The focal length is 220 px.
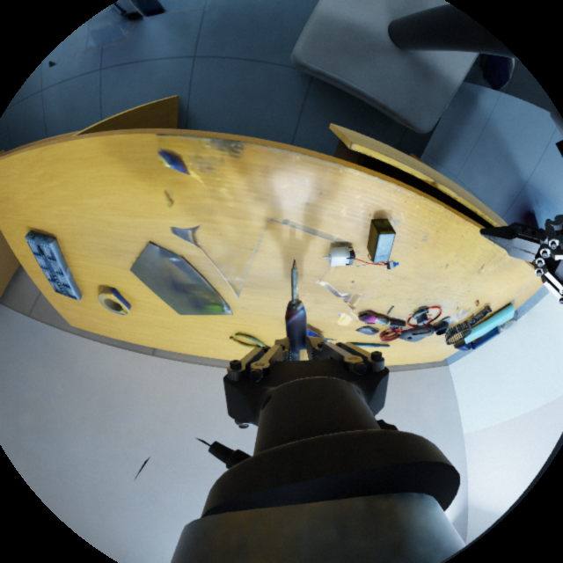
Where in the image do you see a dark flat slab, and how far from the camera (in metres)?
(186, 288), 0.284 metres

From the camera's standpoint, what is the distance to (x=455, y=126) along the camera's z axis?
616 mm

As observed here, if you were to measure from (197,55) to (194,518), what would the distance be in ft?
4.75

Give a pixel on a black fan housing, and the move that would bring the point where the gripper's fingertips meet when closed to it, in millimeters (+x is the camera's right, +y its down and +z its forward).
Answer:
(471,322), offset (411, 33, 145)

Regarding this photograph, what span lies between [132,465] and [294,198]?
581mm

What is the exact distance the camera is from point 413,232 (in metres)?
0.22

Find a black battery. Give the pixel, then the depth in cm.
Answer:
(380, 237), 19.3 cm

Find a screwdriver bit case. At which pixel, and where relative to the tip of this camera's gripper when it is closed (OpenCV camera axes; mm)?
(48,250), offset (-357, -105, -29)

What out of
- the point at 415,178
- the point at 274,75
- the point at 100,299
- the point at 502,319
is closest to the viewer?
the point at 415,178

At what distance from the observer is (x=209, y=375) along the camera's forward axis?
47.6 centimetres

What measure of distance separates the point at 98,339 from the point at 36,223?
37.5 centimetres

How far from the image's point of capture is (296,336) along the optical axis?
0.21 m

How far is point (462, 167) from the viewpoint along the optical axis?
0.63 m

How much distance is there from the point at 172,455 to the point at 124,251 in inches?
16.54

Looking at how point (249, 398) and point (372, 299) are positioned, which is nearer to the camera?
point (249, 398)

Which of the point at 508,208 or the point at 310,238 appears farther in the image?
the point at 508,208

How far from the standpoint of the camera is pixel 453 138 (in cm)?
64.5

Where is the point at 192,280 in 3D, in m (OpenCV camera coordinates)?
(-0.114, -0.002, 0.270)

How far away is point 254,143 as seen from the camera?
15.0 cm

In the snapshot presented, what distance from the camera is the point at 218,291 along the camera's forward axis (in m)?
0.30

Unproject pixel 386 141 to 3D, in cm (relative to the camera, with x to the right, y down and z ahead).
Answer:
(50.4, -67.3, 84.6)
